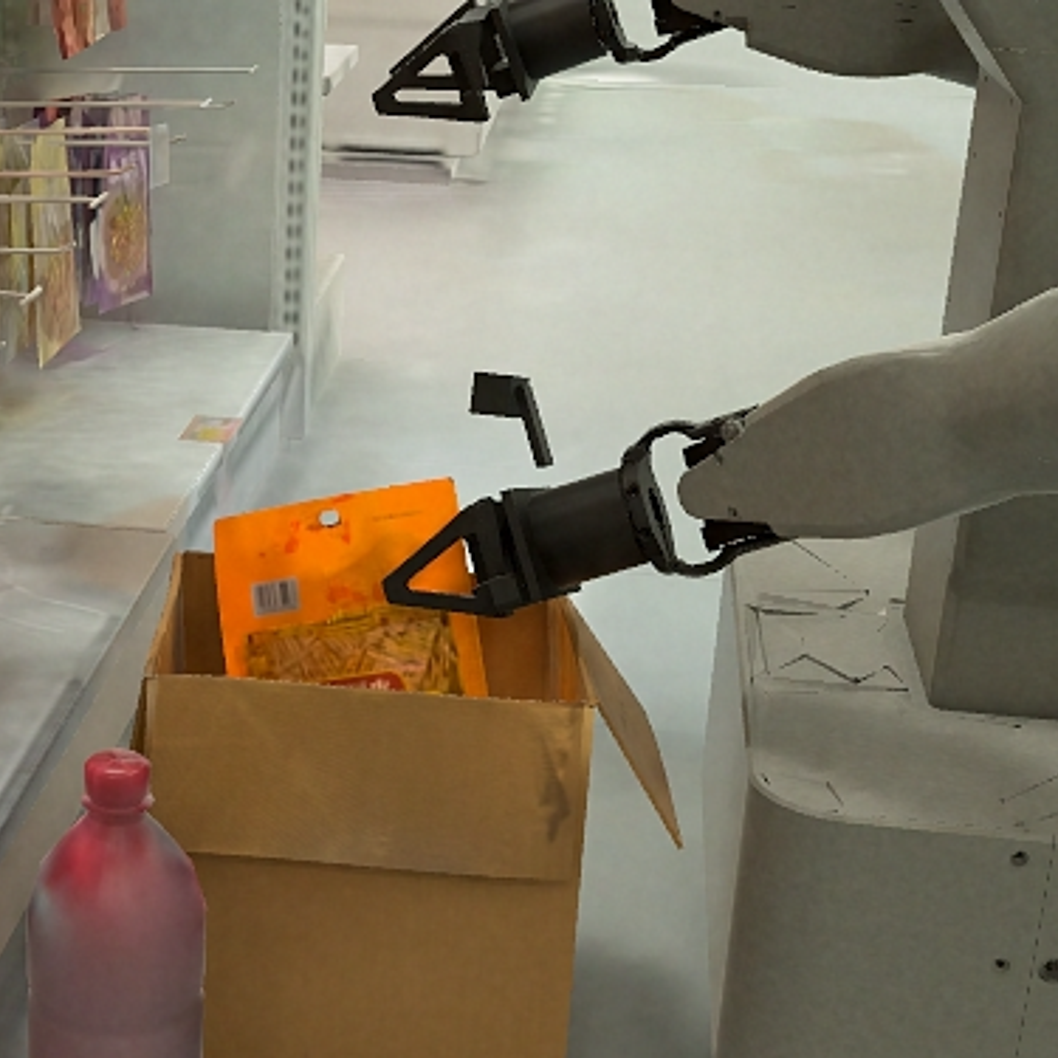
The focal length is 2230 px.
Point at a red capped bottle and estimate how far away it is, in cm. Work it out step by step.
Pixel: (86, 1045)
Opposite edges: (28, 983), (203, 983)
Size in the image = 203 − 28 = 175 px
True size ≈ 8.5 cm
Depth = focal length × true size ÷ size in the image = 2230 × 8.5 ÷ 175 = 108.3 cm
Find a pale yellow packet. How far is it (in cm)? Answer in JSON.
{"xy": [66, 325], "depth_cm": 216.4}
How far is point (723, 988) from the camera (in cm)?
125.4
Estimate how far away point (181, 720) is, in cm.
122.5
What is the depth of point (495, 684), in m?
1.422
